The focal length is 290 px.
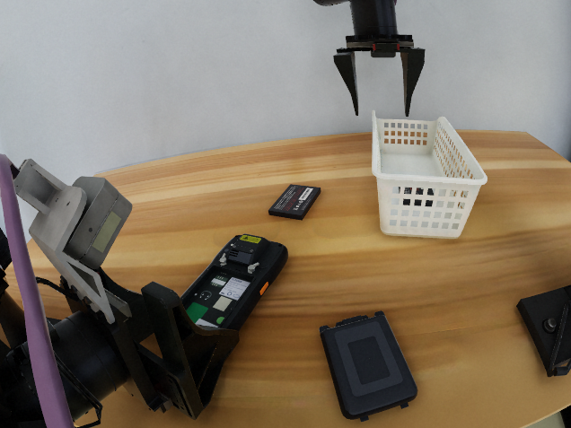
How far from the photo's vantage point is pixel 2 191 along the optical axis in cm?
5.9

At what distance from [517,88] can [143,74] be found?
893 mm

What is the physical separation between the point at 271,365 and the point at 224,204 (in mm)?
274

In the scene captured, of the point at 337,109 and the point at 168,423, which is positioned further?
the point at 337,109

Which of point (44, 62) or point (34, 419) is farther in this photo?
point (44, 62)

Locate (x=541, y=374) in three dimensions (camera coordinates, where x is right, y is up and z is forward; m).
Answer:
(0.215, -0.130, 0.144)

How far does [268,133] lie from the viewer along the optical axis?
2.049ft

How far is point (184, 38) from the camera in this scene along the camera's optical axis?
1.652 ft

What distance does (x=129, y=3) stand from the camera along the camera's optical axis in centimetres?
44.7

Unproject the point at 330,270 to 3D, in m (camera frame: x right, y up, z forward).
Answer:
(0.047, -0.058, 0.290)

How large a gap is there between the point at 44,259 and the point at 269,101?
0.545 metres

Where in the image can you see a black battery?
[292, 204]

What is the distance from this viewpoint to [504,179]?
38.5cm

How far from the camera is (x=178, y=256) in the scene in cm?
34.3

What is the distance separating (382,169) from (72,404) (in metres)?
0.480

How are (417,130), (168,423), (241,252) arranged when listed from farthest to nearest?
(417,130) > (241,252) > (168,423)

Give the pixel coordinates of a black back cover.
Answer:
[387, 384]

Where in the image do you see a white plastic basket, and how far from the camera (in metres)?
(428, 169), 0.436 metres

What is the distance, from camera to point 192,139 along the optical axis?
0.636 m

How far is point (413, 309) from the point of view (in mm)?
234
